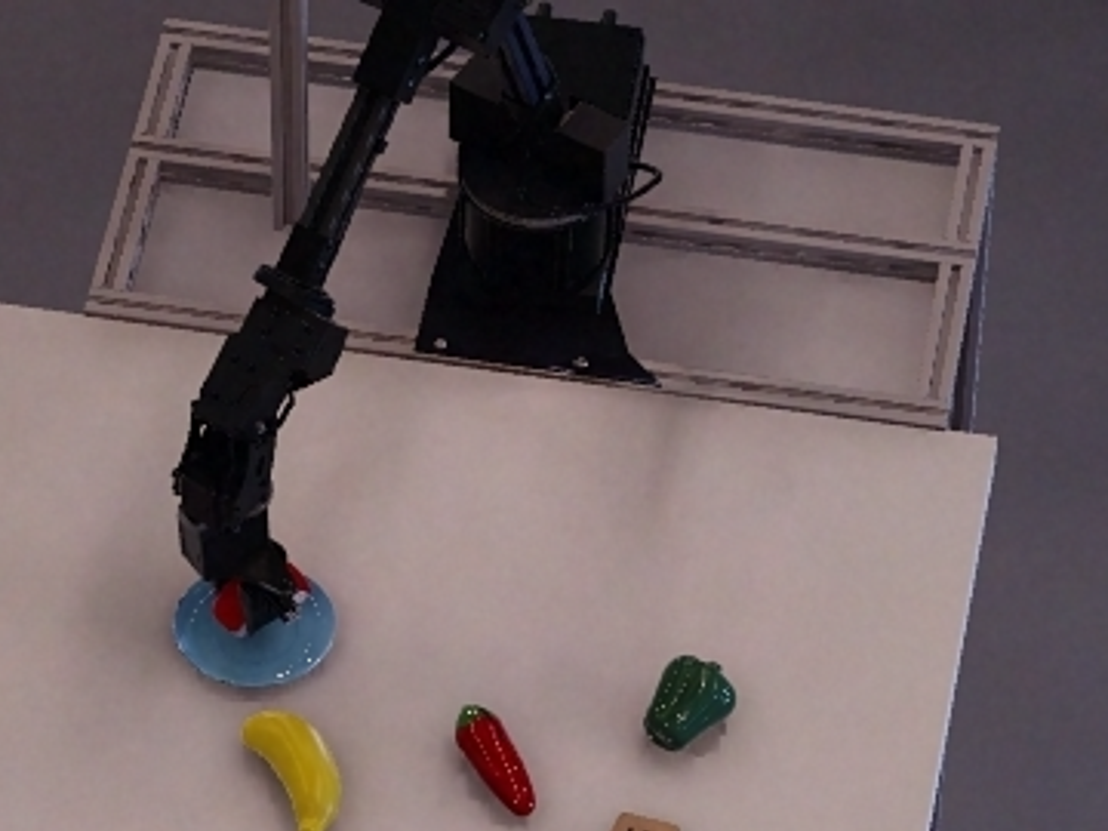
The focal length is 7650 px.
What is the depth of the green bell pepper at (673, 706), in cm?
431.3
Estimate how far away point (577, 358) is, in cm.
455.4
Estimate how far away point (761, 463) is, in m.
4.513
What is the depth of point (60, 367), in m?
4.558
